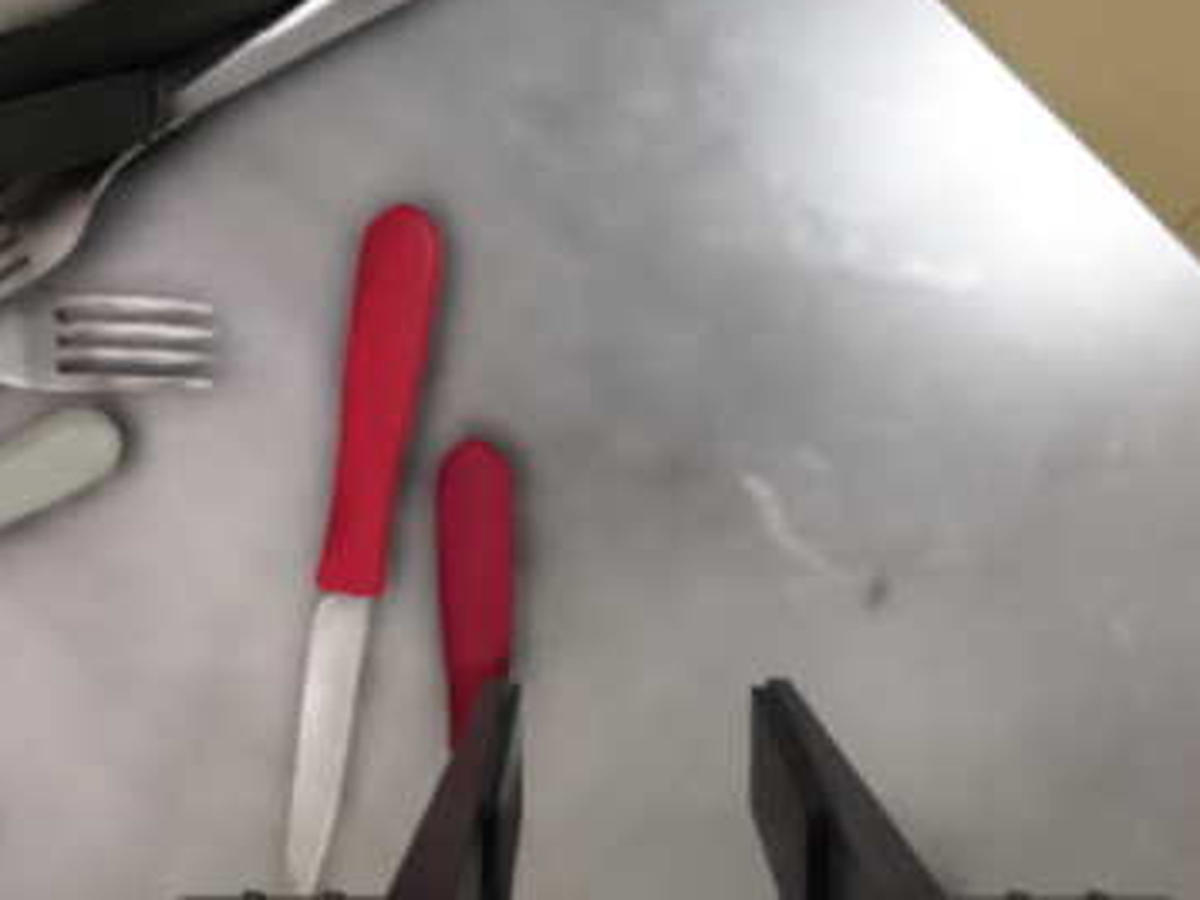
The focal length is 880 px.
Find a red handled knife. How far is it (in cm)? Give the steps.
Location: (473, 507)
Endpoints: (438, 596), (514, 596)
Apparent size = 514 − 438 = 76 px
Actual size ≈ 1.9 cm
Depth = focal length × actual size ÷ apparent size = 880 × 1.9 ÷ 76 = 22.0 cm
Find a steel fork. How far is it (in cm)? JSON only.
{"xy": [69, 190], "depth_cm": 21.2}
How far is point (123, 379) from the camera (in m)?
0.218
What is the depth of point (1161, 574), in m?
0.227
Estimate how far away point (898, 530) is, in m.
0.227
